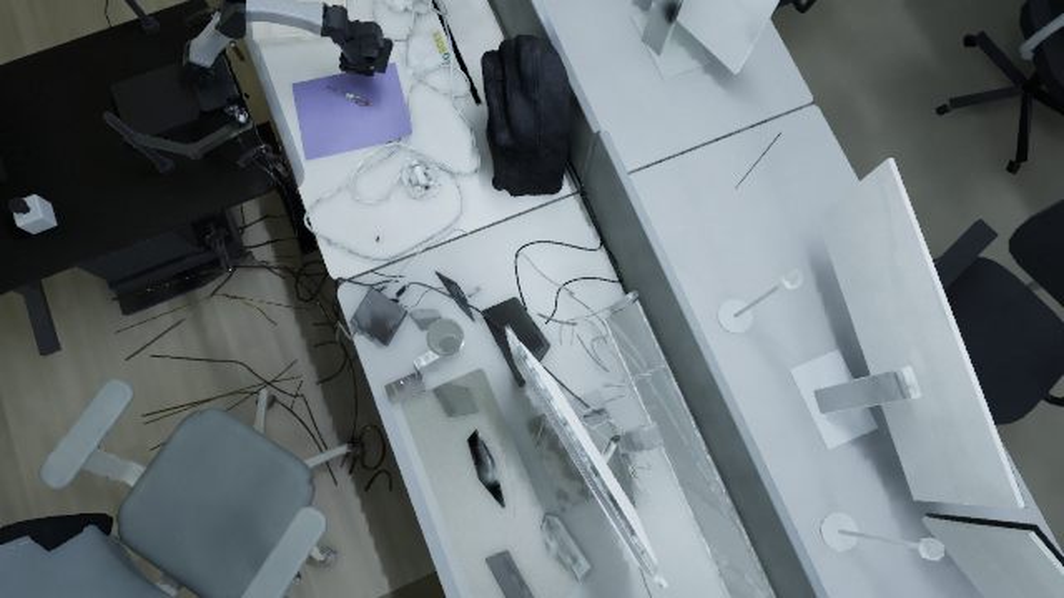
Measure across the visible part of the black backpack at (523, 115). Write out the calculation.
Actual size: about 21.7 cm
Endpoints: (487, 118), (570, 112)
Size in pixels = sqrt((570 - 487)^2 + (118 - 112)^2) = 83 px
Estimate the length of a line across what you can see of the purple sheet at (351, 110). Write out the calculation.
Actual size: about 32.2 cm
Endpoints: (297, 122), (403, 100)
Size in pixels = sqrt((403 - 297)^2 + (122 - 100)^2) = 108 px
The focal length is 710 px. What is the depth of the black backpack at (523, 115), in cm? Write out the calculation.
Depth = focal length * actual size / size in pixels = 710 * 21.7 / 83 = 185.6 cm
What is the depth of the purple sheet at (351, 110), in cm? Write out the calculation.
Depth = focal length * actual size / size in pixels = 710 * 32.2 / 108 = 211.7 cm
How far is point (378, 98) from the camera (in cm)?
214.5
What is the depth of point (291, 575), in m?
1.856
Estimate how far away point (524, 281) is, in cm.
202.9
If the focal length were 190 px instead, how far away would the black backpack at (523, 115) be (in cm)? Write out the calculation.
Depth = focal length * actual size / size in pixels = 190 * 21.7 / 83 = 49.7 cm
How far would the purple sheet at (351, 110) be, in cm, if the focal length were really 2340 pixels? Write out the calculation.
Depth = focal length * actual size / size in pixels = 2340 * 32.2 / 108 = 697.7 cm
